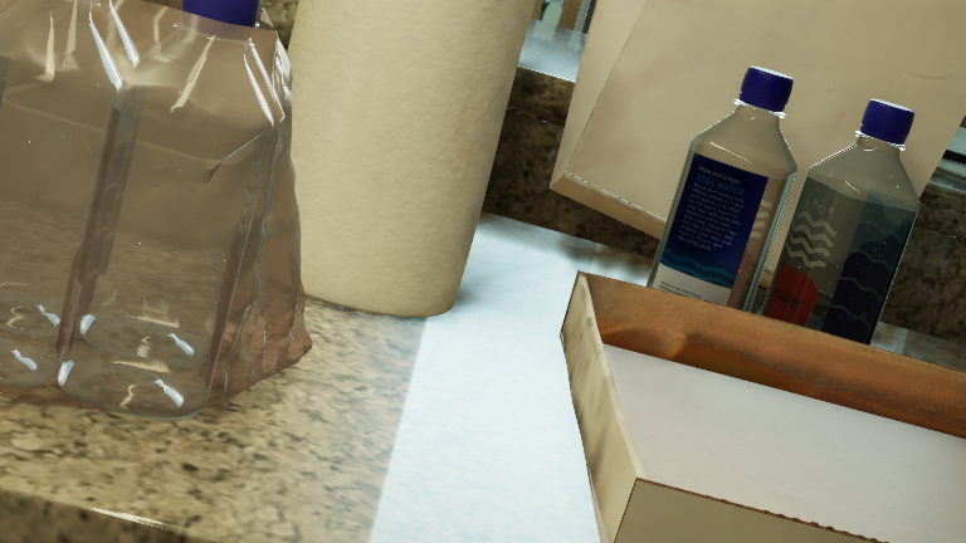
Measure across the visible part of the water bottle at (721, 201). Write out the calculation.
True size ≈ 6.7 cm
Edge pixels: (676, 187), (779, 220)
Size in the image = √((779 − 676)² + (220 − 187)²) = 108 px
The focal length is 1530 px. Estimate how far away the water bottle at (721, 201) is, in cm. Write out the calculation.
Distance = focal length × true size / size in the image = 1530 × 6.7 / 108 = 94.9 cm
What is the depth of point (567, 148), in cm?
110.9
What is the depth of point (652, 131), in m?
1.022
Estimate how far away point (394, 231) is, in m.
0.841
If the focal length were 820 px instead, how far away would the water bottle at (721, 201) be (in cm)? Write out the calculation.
Distance = focal length × true size / size in the image = 820 × 6.7 / 108 = 50.9 cm
